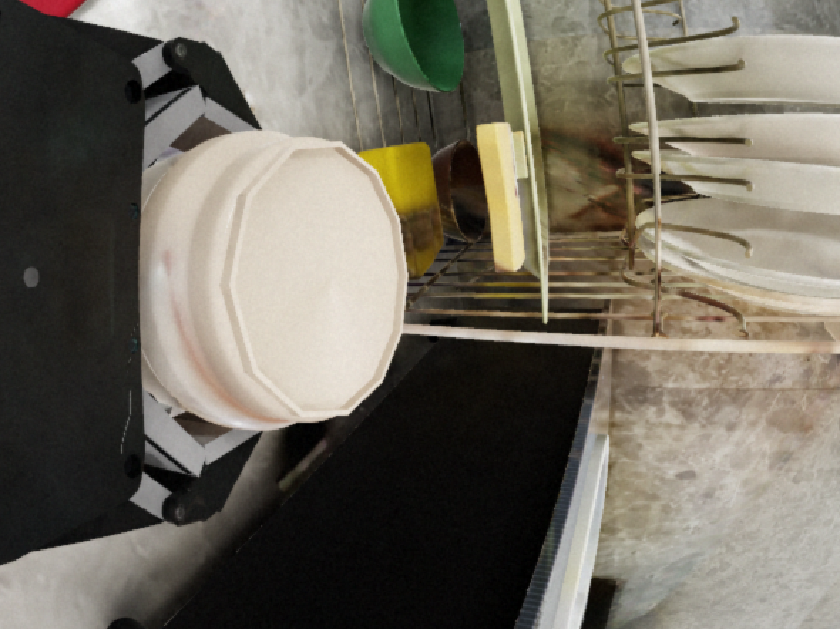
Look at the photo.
Operator: Tell me whether the small green bowl at column 426, row 57 is left or right of the end effector.
Robot: Right for the small green bowl at column 426, row 57.
Operator: Alignment to the wire dish rack at column 659, row 336, two components please: lateral and vertical. No need to be exact.
Robot: Roughly 0.17 m right and 0.03 m down.
Operator: According to the camera on the gripper, do we move up or down to point at the small green bowl at column 426, row 57?
Robot: The answer is up.
Operator: How far is the wire dish rack at column 659, row 336 from where the picture was taken? No need to be exact.
Robot: 0.19 m, roughly.
Operator: What's the along-axis gap between the gripper tips and the small green bowl at column 426, row 57? No need to be exact.
Robot: I'd say 0.20 m.
